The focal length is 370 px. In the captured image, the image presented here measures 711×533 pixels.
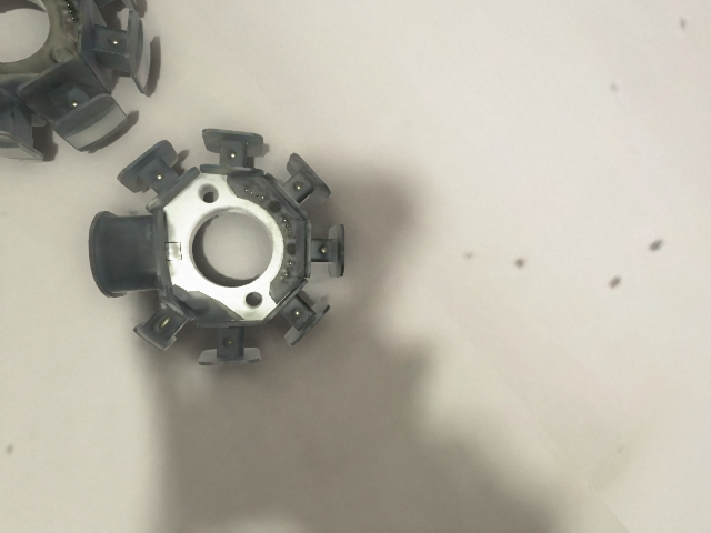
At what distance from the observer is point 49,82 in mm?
120

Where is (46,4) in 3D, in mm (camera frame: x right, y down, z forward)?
(-105, -88, 125)

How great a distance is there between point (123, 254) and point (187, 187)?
31mm

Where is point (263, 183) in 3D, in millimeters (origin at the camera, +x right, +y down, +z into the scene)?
(-35, -31, 140)

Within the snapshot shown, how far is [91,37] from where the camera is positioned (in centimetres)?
12.6

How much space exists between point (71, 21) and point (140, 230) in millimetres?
76

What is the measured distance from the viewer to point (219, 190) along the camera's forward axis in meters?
0.136

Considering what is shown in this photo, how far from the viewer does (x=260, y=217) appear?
140mm

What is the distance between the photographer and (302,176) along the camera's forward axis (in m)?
0.144

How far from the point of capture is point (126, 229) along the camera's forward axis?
0.396ft

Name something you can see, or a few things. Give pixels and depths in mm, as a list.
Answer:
- dark grey ring (128,265): 120 mm

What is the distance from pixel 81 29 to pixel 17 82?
2.8 cm

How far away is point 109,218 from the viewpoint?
0.400 ft

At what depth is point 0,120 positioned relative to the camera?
11.9 centimetres

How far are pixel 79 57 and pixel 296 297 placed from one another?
0.365 feet
